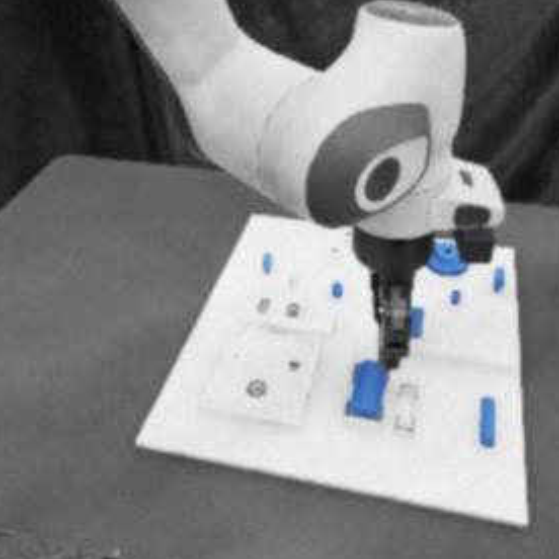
**Which of the two, the surface at (446,163) or the surface at (357,77), is further from the camera?**
the surface at (446,163)

**please estimate depth for the surface at (489,404)**
~630mm

**For my depth test, please say which of the surface at (381,128) and the surface at (57,302) is the farther object.**
the surface at (57,302)

